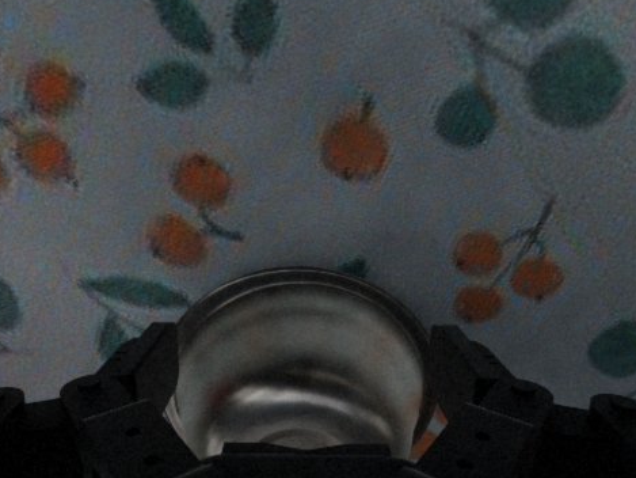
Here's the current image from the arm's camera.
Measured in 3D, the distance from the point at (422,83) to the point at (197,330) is 13.8cm.
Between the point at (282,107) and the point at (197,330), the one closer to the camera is the point at (282,107).
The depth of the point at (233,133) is 17.6cm.
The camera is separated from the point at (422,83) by 17.1cm.
